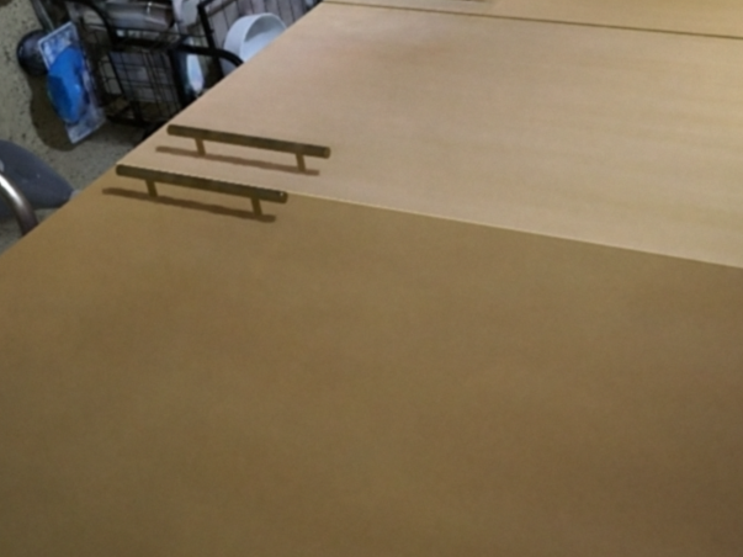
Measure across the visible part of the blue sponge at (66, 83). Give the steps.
True size ≈ 12.1 cm
Edges: (61, 52), (73, 121)
Size in the image = √((73 - 61)² + (121 - 52)²) = 70 px
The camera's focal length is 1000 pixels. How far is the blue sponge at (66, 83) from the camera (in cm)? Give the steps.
Depth = focal length × true size / size in the image = 1000 × 12.1 / 70 = 172.9 cm
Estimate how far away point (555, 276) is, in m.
0.875
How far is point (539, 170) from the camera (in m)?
1.025
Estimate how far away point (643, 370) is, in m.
0.769
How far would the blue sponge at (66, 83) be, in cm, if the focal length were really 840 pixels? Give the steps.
Depth = focal length × true size / size in the image = 840 × 12.1 / 70 = 145.2 cm
